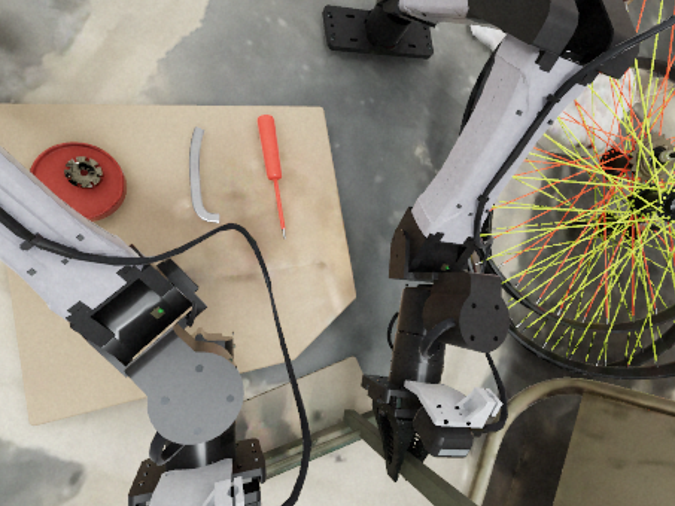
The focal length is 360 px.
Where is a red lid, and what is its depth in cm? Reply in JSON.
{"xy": [111, 198], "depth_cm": 42.7}
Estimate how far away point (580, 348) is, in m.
0.734
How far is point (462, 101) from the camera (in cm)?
68.6
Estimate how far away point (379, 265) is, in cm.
59.0
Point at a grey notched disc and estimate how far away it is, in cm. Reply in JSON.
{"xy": [70, 164], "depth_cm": 40.9}
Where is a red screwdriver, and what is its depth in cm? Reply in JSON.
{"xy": [273, 155], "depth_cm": 49.7}
